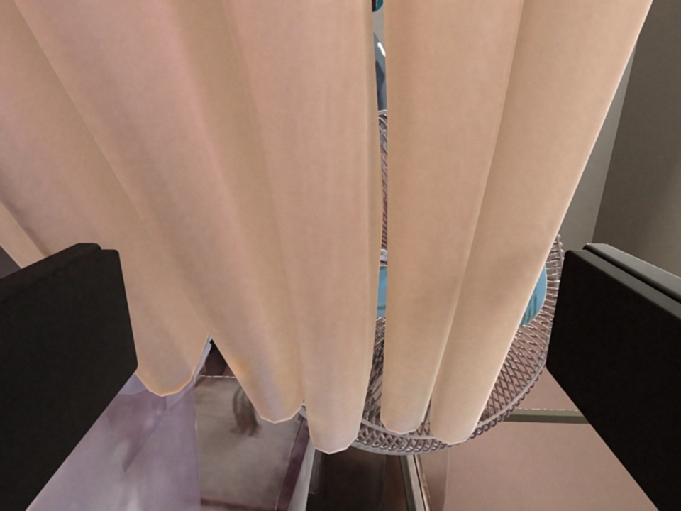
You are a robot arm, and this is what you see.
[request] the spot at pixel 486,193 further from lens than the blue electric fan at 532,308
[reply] No
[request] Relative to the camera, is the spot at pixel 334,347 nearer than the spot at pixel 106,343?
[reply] No
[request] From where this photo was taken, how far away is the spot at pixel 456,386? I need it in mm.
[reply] Approximately 126 mm.
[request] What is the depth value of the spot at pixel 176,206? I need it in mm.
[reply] Looks like 77 mm.
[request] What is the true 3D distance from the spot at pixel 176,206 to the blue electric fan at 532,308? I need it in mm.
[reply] 366 mm or so.
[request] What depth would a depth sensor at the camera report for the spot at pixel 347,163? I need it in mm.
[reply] The depth is 69 mm.
